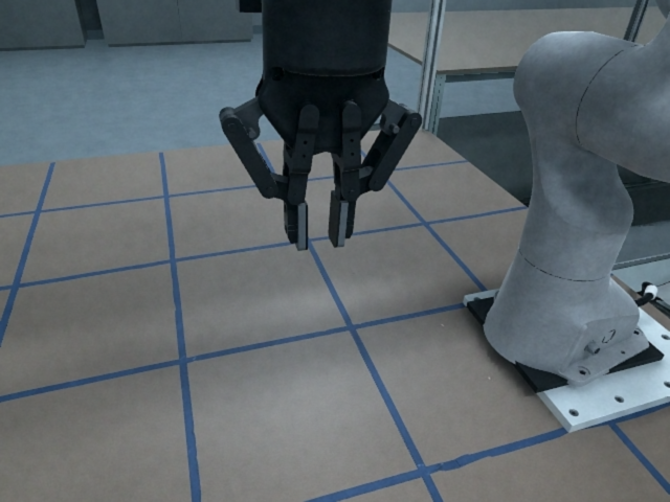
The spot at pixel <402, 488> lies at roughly 21.1 inches from the camera.
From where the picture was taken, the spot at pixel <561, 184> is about 21.8 inches away.
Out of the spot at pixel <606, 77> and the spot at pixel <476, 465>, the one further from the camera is the spot at pixel <476, 465>.
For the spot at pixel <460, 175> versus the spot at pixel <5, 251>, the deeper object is the spot at pixel <460, 175>.
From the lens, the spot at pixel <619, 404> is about 24.4 inches away.
